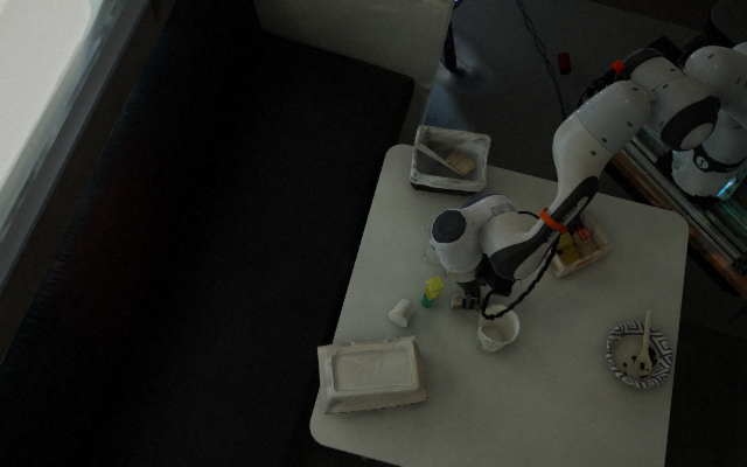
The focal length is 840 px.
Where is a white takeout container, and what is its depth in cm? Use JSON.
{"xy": [385, 369], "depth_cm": 177.6}
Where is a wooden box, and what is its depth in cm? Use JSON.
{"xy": [595, 249], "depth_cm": 199.5}
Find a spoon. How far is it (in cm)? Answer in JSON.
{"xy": [643, 354], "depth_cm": 188.5}
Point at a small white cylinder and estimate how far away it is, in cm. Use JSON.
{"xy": [403, 308], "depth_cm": 186.8}
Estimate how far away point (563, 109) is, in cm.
300.0
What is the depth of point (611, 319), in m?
1.93
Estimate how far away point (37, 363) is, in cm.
172.8
